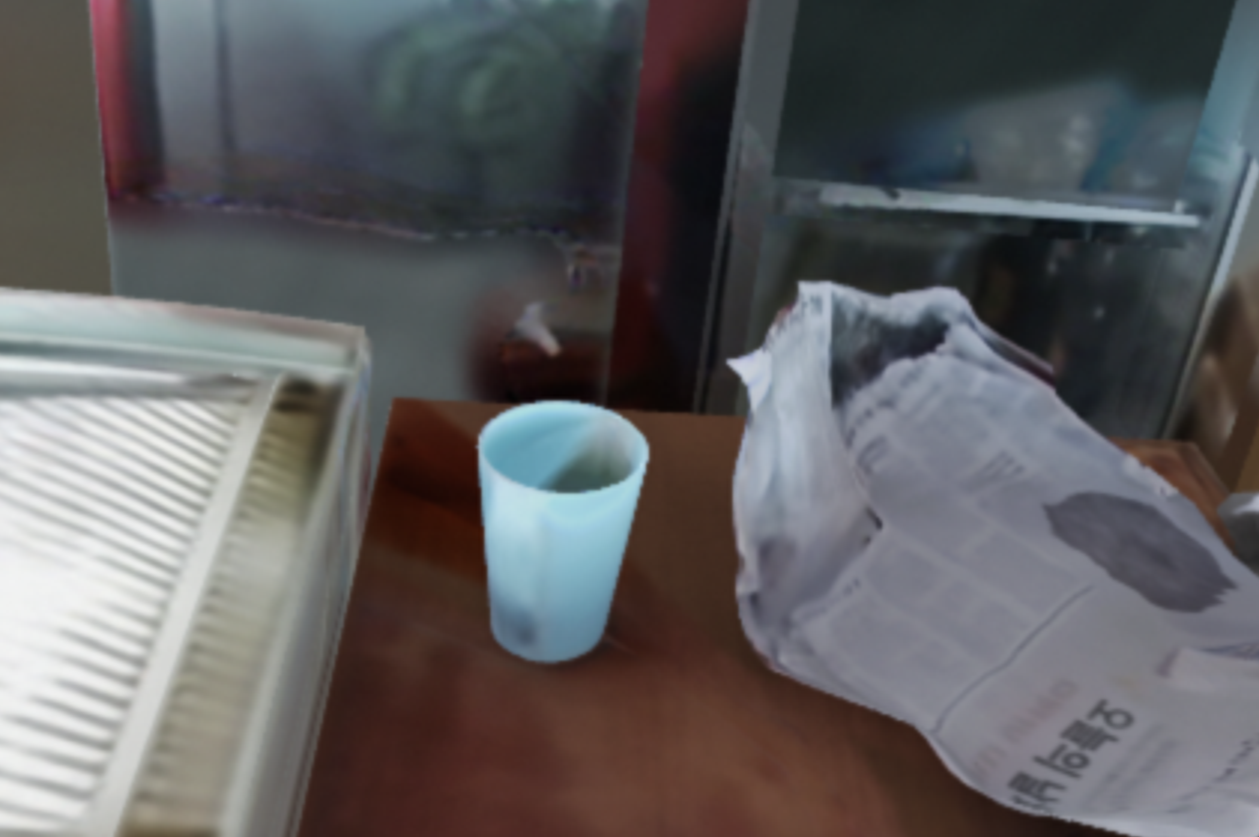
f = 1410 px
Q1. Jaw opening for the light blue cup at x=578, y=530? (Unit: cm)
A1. Roughly 6.7 cm.

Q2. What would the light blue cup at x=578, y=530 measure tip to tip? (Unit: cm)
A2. Roughly 12.7 cm.

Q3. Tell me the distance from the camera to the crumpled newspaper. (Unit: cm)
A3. Roughly 79.2 cm.

